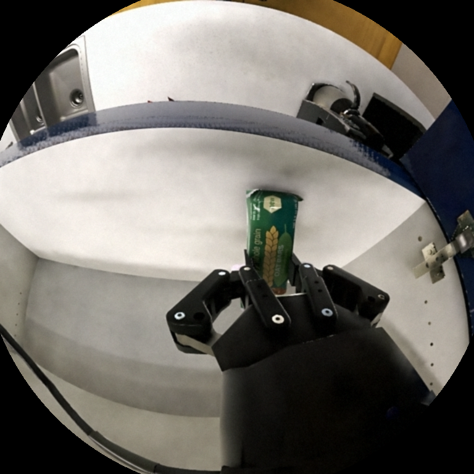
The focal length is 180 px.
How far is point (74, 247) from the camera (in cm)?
23.4
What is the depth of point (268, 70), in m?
0.439
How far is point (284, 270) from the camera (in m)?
0.153
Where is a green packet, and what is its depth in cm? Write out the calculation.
Position in the image: (274, 229)
Opposite edges: (246, 236), (293, 246)
Span in the image = √((293 - 246)² + (246 - 236)²) = 48 px
Actual span ≈ 4.0 cm
Depth = focal length × actual span / span in the image = 180 × 4.0 / 48 = 15.0 cm
